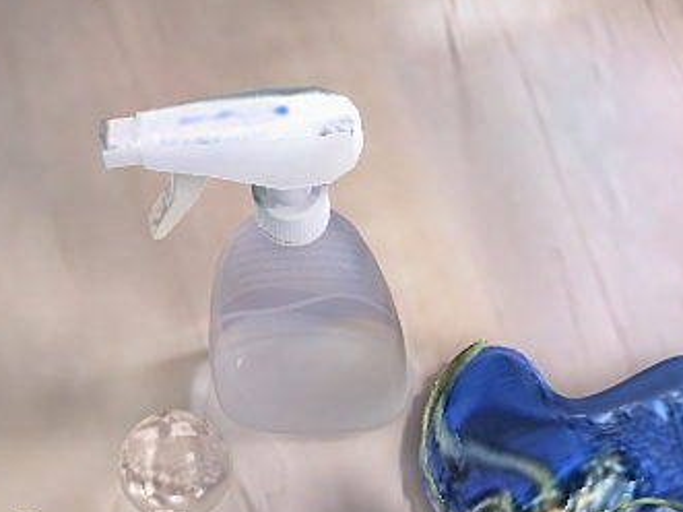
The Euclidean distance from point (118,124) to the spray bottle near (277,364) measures 164 millimeters.
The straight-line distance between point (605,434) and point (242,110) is 240 millimeters.
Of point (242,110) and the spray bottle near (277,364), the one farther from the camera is the spray bottle near (277,364).
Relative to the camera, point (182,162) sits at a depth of 802 millimeters.
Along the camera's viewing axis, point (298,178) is 816 millimeters out.
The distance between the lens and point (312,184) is 825 millimeters.
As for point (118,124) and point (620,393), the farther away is point (620,393).
